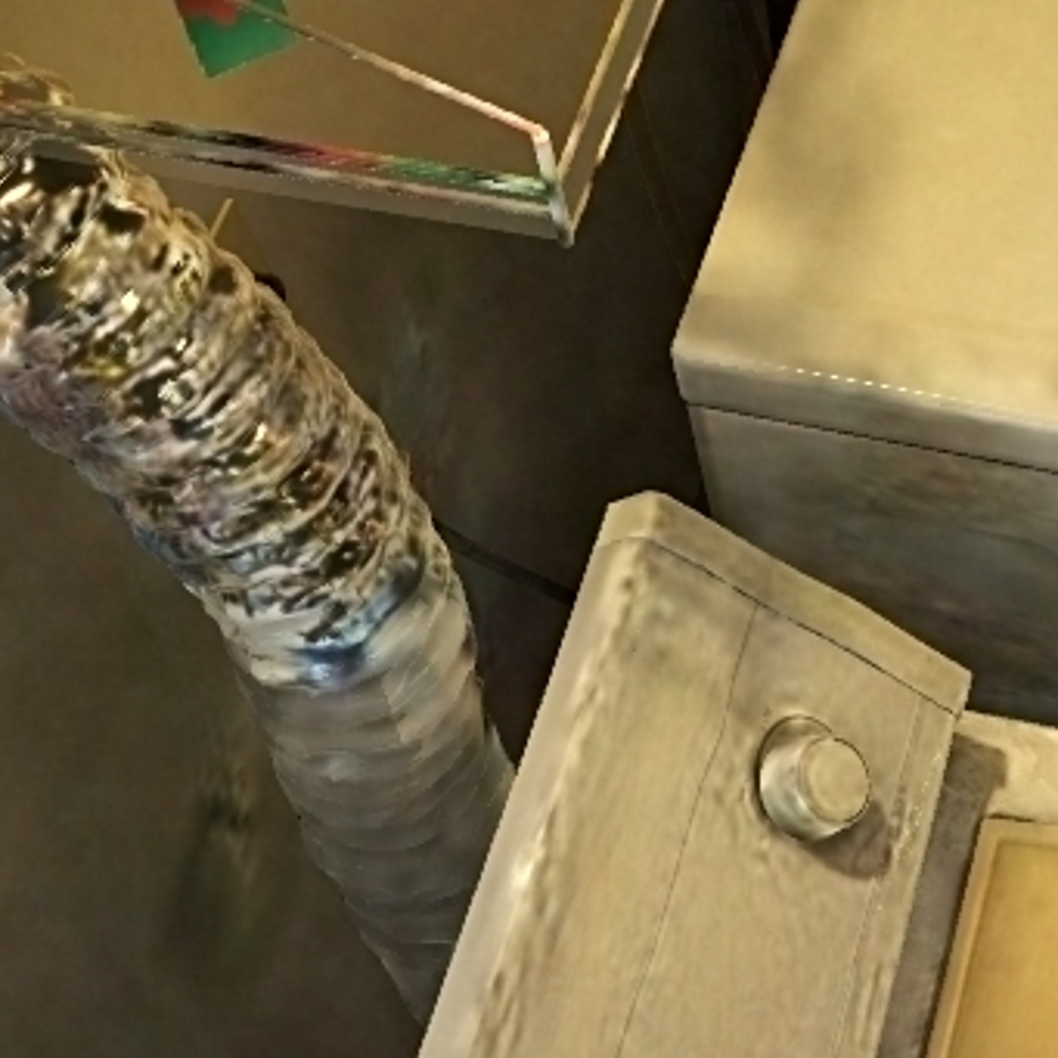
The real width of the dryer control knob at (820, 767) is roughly 4.3 centimeters.
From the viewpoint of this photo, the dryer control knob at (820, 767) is 83.8 centimeters away.
